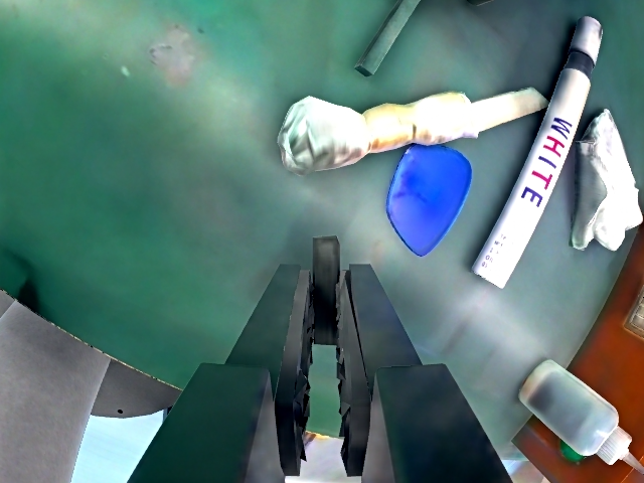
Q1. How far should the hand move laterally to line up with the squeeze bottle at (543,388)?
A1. Right: 14.2 cm.

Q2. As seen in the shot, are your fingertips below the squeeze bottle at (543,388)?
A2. No.

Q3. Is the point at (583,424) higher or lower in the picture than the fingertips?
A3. Lower.

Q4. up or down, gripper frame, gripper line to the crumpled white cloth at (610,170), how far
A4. Up: 3.1 cm.

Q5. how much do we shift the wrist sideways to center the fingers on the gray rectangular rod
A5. Right: 1.2 cm.

